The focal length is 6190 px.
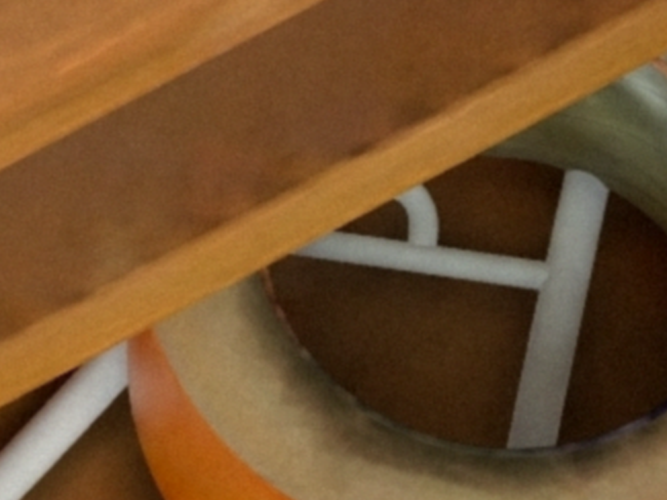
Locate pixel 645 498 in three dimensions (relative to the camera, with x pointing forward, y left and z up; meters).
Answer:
(0.949, -0.048, -0.038)

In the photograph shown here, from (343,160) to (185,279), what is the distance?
27mm

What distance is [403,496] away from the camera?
0.947m

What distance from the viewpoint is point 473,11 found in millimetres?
865

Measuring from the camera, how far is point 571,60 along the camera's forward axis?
86.7 centimetres

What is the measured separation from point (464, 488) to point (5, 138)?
0.325 metres

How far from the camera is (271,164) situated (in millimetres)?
853

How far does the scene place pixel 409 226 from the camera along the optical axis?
1.024m

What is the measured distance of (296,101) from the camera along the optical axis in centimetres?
85.7

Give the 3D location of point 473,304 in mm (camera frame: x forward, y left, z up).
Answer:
(1022, -23, -9)

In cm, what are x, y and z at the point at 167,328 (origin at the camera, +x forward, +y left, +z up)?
(95.8, 2.6, -1.2)

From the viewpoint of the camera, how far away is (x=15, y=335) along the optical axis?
839mm

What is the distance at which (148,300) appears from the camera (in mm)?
852

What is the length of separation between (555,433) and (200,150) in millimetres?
168

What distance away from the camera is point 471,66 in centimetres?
86.1
